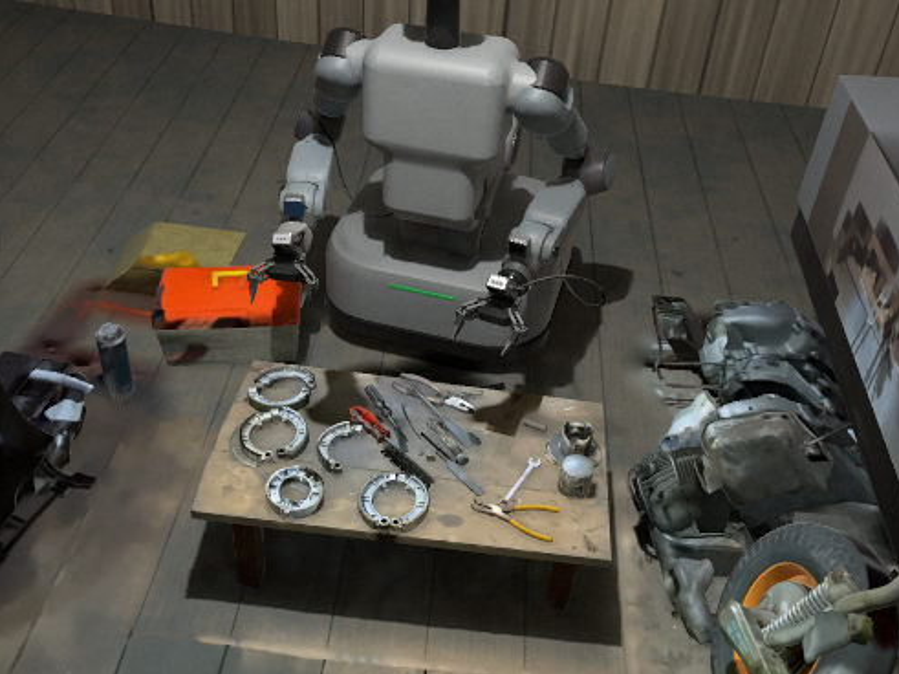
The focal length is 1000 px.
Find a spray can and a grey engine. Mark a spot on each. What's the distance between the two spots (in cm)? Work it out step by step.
Spray can: pixel (110, 336), depth ≈ 224.7 cm
Grey engine: pixel (773, 473), depth ≈ 184.6 cm
Difference in the image plane ≈ 135.9 cm
Depth difference = 224.7 − 184.6 = 40.1 cm
Distance = √(difference in the image plane² + depth difference²) = √(135.9² + 40.1²) = 141.7 cm
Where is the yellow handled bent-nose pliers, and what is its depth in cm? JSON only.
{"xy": [491, 510], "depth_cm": 178.7}
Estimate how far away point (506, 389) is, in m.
2.424
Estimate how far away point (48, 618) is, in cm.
188.7
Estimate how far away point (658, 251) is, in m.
2.904
